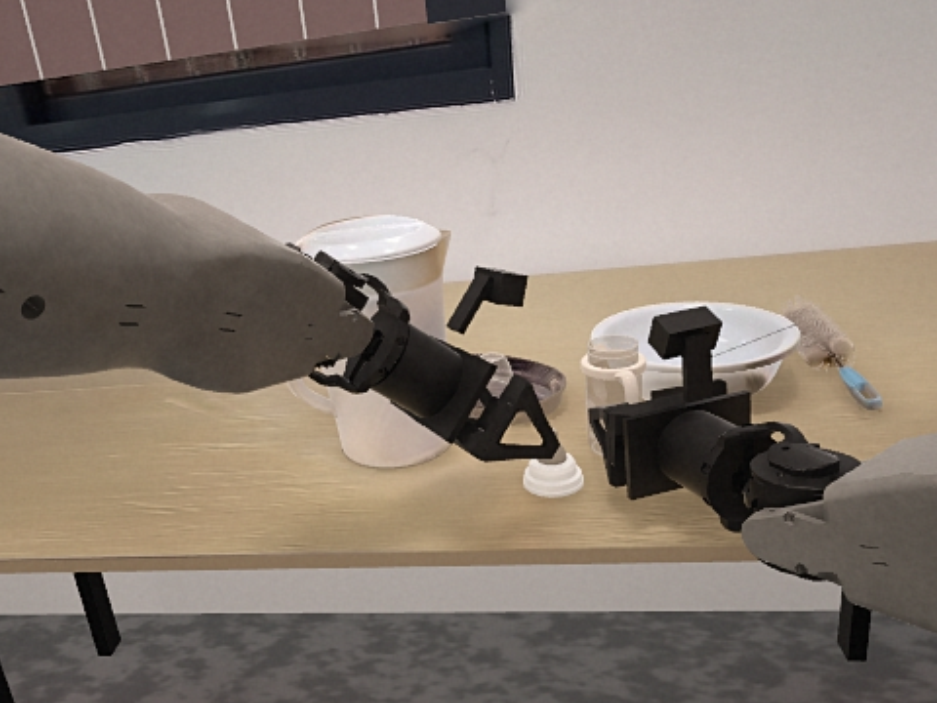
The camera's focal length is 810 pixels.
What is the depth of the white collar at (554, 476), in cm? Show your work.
Real size ≈ 4.9 cm
Opposite edges: (523, 481), (581, 472)
Apparent size = sqrt((581 - 523)^2 + (481 - 472)^2) = 59 px
Depth = focal length * real size / apparent size = 810 * 4.9 / 59 = 67.3 cm
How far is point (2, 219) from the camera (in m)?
0.298
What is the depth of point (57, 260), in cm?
31.8
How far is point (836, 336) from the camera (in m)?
0.828
